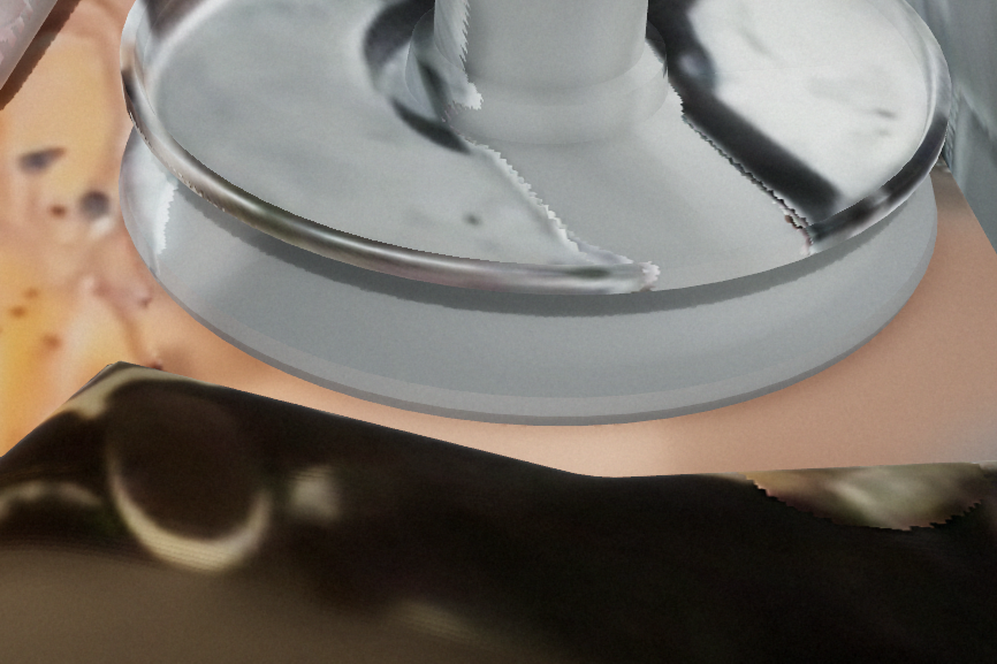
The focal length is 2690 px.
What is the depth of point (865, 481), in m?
0.390
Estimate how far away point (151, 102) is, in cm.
46.6
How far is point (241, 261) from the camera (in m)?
0.461
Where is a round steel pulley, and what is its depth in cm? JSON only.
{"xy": [752, 117], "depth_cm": 47.9}
